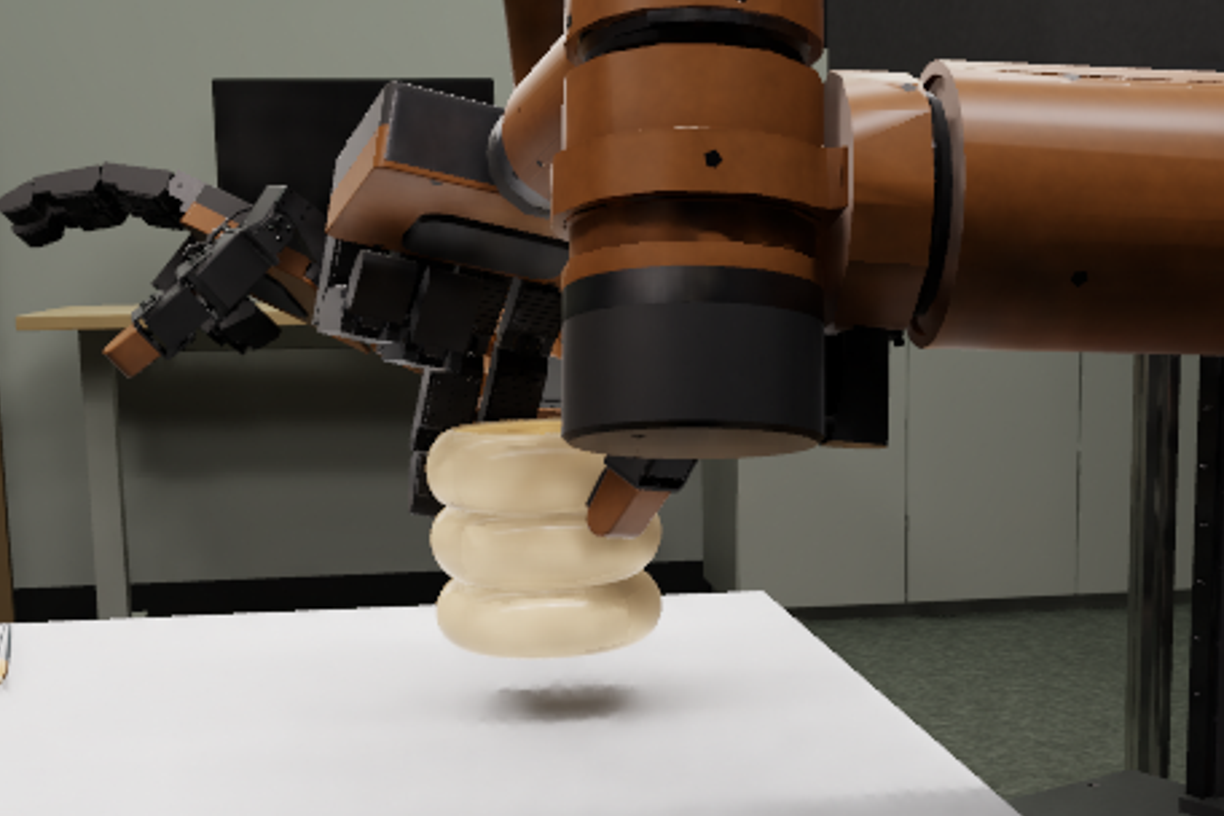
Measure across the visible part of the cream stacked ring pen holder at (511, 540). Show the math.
Physical size ≈ 10.1 cm
Edges: (432, 544), (660, 533)
Apparent size = √((660 - 432)² + (544 - 533)²) = 228 px
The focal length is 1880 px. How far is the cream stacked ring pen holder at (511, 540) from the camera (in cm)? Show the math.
Depth = focal length · physical size / apparent size = 1880 · 10.1 / 228 = 83.3 cm
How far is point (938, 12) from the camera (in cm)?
109.6
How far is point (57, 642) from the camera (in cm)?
101.7
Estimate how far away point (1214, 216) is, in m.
0.534
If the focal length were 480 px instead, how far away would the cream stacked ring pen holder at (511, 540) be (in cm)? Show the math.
Depth = focal length · physical size / apparent size = 480 · 10.1 / 228 = 21.3 cm
